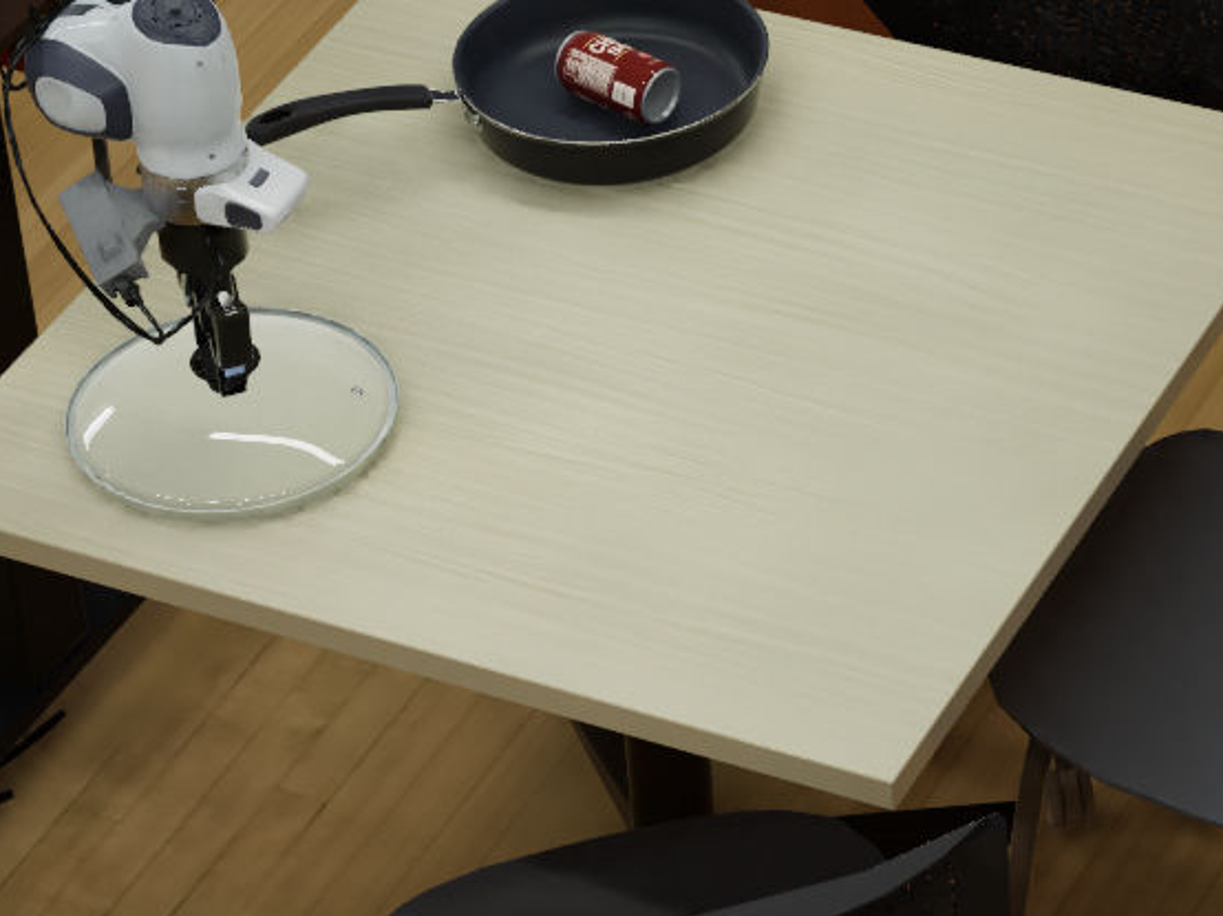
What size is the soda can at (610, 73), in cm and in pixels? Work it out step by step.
True size ≈ 11.4 cm
Edge pixels: (559, 51), (677, 103)
Apparent size = √((677 - 559)² + (103 - 51)²) = 129 px
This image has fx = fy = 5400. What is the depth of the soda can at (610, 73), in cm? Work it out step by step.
Distance = focal length × true size / apparent size = 5400 × 11.4 / 129 = 477.2 cm
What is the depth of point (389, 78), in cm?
482.2
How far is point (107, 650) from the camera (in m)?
5.338
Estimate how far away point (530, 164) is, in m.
4.659
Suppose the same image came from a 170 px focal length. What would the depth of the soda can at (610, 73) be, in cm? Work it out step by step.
Distance = focal length × true size / apparent size = 170 × 11.4 / 129 = 15.0 cm
